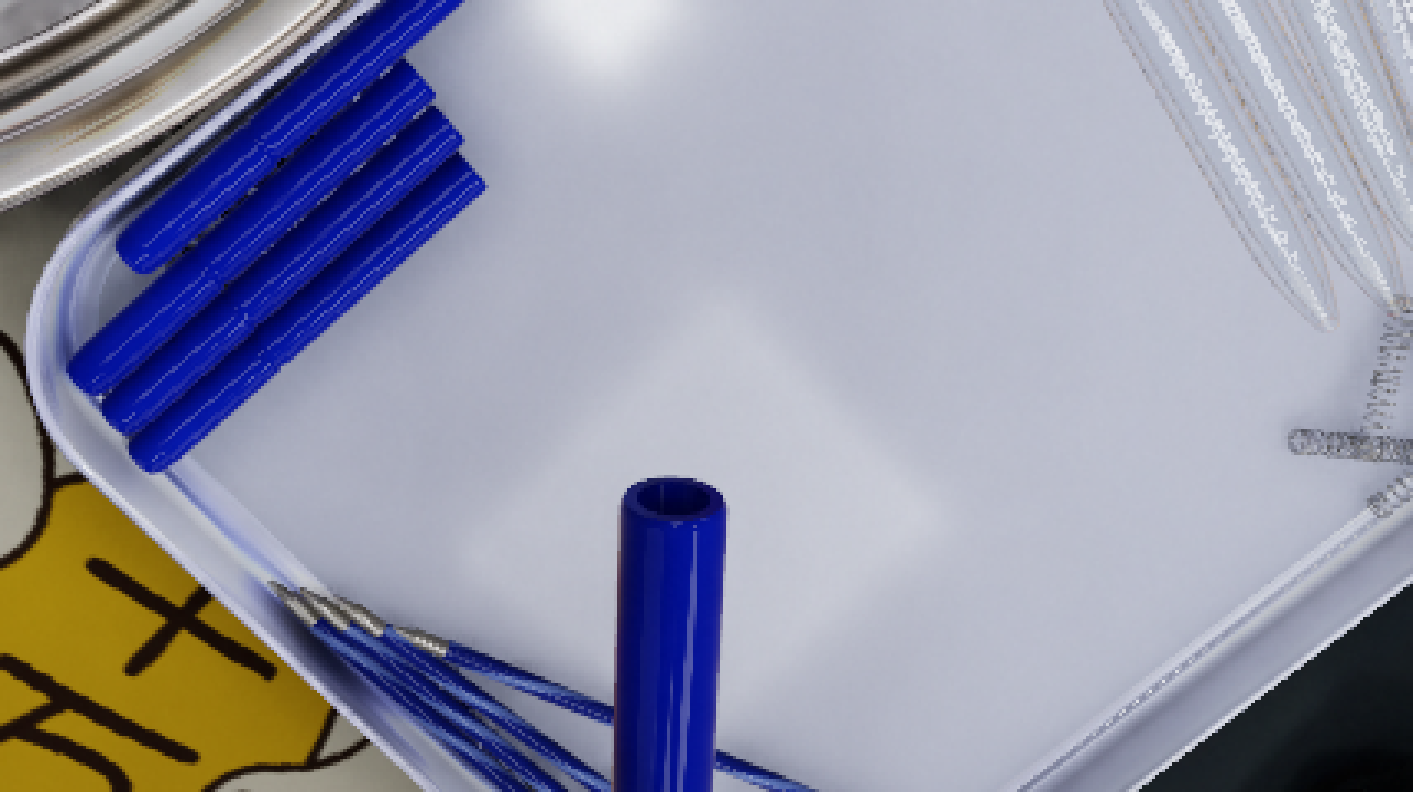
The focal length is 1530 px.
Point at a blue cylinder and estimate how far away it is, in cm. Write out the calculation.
Location: (222, 318)
Edge pixels: (108, 425), (448, 122)
Size in the image = √((448 − 108)² + (425 − 122)²) = 455 px
Physical size ≈ 5.6 cm
Depth = focal length × physical size ÷ size in the image = 1530 × 5.6 ÷ 455 = 18.8 cm
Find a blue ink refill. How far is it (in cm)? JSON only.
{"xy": [397, 664], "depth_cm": 21.7}
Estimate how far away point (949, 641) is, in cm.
24.9
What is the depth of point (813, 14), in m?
0.199
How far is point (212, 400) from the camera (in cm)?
19.0
